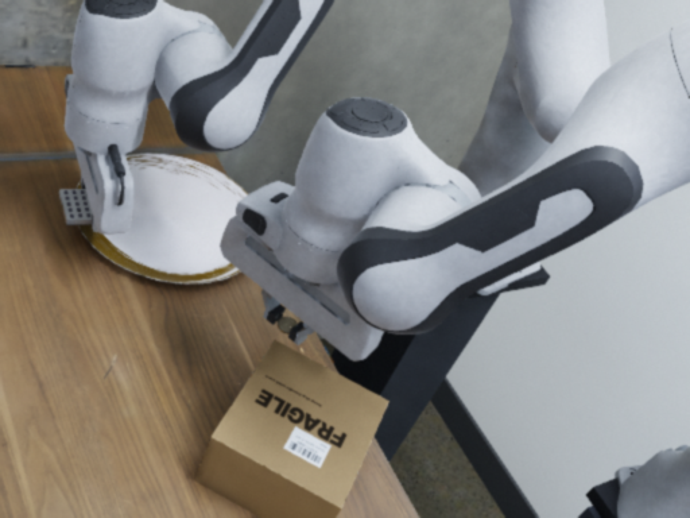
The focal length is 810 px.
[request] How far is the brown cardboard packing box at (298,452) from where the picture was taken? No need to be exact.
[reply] approximately 82 cm
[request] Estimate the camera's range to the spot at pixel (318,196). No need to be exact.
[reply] approximately 72 cm
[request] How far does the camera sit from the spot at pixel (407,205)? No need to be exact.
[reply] approximately 69 cm
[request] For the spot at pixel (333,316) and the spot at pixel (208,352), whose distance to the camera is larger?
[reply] the spot at pixel (208,352)
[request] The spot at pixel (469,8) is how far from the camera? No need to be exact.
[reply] approximately 161 cm
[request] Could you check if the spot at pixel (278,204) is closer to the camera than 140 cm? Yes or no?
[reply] yes
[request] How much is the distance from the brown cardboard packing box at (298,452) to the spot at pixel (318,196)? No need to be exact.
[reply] approximately 27 cm
